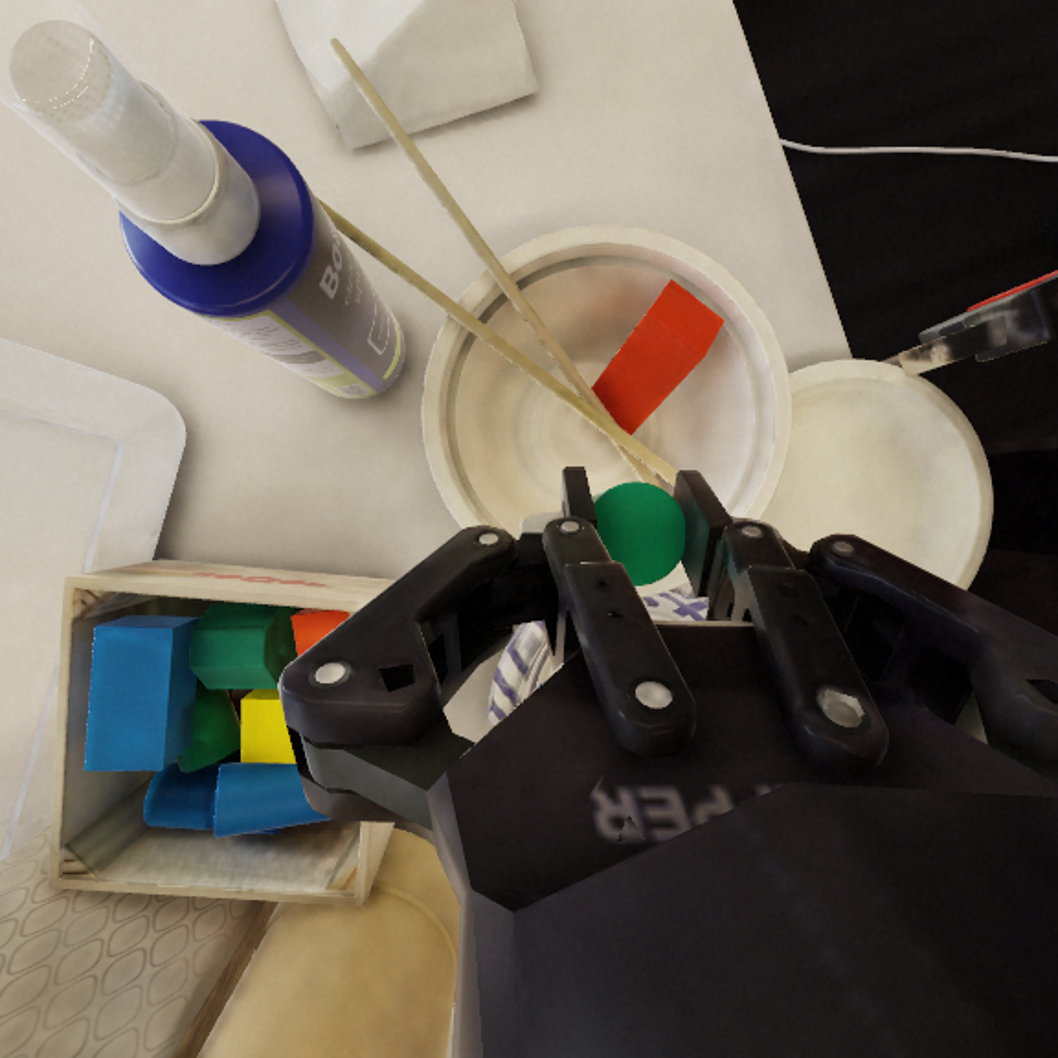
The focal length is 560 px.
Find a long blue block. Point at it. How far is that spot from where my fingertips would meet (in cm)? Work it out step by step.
Where the fingertips would meet: at (628, 494), depth ≈ 17.2 cm
Long blue block: at (138, 680), depth ≈ 22.9 cm
Ahead = object depth − fingertip depth = 22.9 − 17.2 = 5.7 cm
Right of the fingertips ≈ -19.0 cm
Down from the fingertips ≈ 7.2 cm
Total distance = √(ahead² + right² + down²) = √(5.7² + (-19.0)² + 7.2²) = 21.1 cm
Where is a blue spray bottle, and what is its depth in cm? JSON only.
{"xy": [340, 333], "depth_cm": 19.6}
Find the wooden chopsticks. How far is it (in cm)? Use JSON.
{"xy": [349, 65], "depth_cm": 18.3}
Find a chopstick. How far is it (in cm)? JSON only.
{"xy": [553, 382], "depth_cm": 24.1}
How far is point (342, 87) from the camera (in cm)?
25.6
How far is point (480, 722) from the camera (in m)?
0.30
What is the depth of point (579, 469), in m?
0.16
